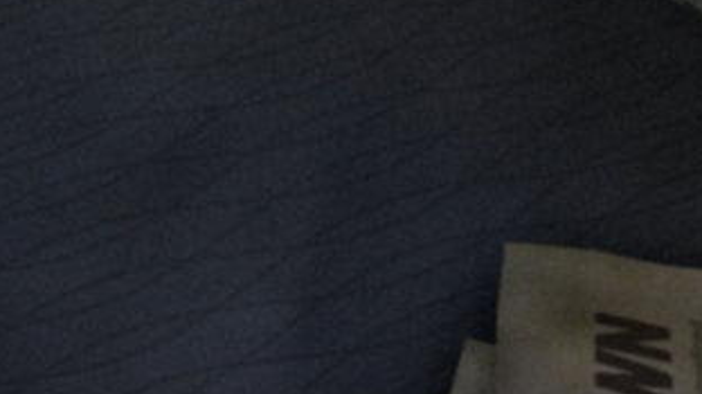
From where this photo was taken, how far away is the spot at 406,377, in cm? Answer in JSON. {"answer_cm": 20.4}
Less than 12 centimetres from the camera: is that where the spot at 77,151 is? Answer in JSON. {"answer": false}
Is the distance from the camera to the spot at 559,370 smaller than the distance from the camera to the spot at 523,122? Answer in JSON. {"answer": true}
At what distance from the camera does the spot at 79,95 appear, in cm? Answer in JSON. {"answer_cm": 23.6}
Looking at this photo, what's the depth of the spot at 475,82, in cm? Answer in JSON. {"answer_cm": 23.6}
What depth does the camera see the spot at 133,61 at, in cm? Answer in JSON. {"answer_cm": 24.0}
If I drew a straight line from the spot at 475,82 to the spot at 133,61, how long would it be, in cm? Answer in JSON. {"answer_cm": 5.9}
